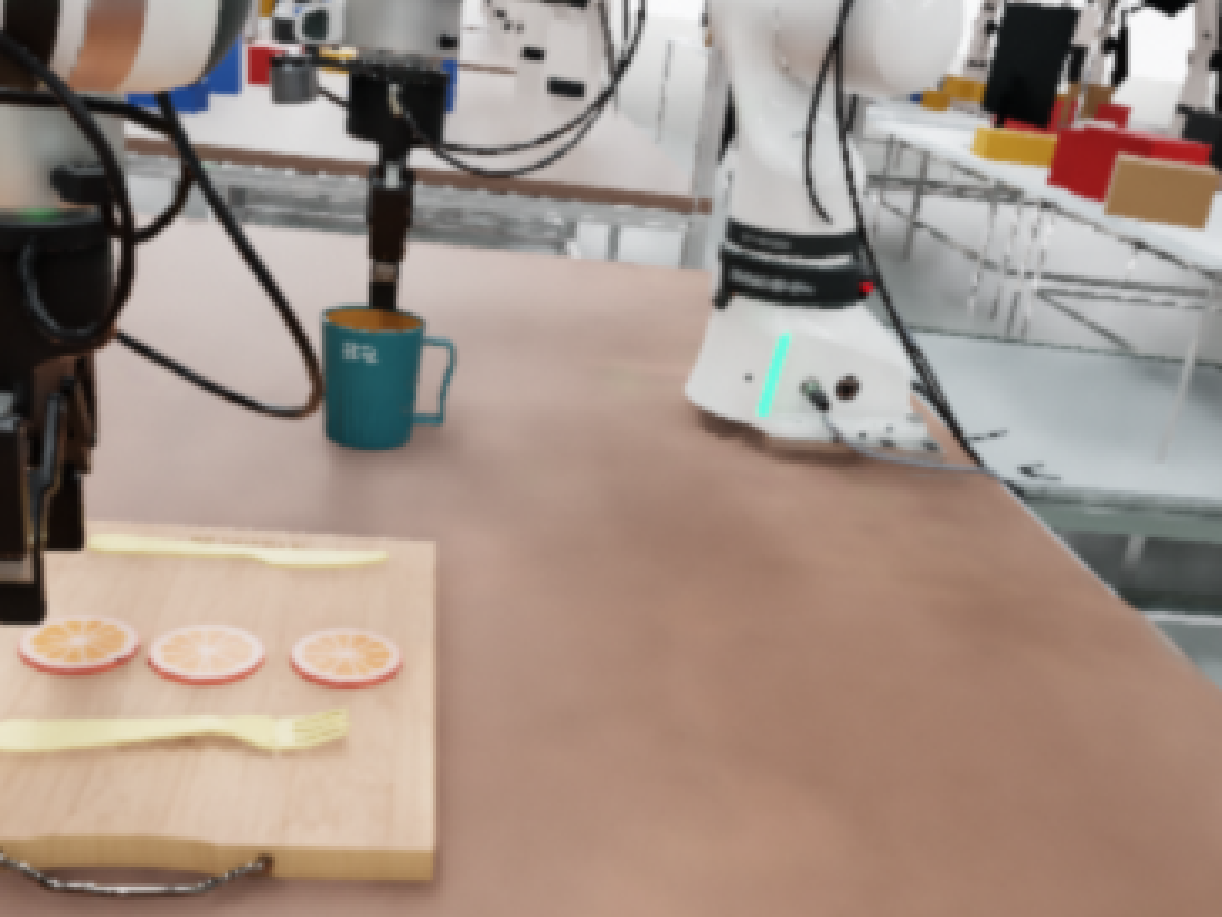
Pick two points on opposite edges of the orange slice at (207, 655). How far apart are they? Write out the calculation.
Physical size: about 5.8 cm
Endpoints: (147, 655), (265, 655)
Size in the image = 265 - 147 = 118 px
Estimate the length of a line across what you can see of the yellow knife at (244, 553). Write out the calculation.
Physical size: about 17.1 cm
Endpoints: (88, 543), (382, 562)
Size in the image = sqrt((382 - 88)^2 + (562 - 543)^2) = 295 px
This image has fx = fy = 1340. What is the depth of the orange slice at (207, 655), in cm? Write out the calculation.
Distance = focal length * physical size / size in the image = 1340 * 5.8 / 118 = 65.9 cm
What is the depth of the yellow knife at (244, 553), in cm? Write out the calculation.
Distance = focal length * physical size / size in the image = 1340 * 17.1 / 295 = 77.7 cm
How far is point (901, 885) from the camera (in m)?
0.616
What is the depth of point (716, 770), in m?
0.686
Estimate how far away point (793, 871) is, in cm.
61.5
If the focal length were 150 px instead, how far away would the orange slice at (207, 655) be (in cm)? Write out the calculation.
Distance = focal length * physical size / size in the image = 150 * 5.8 / 118 = 7.4 cm
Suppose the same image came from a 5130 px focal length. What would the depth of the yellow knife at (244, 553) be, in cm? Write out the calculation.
Distance = focal length * physical size / size in the image = 5130 * 17.1 / 295 = 297.4 cm
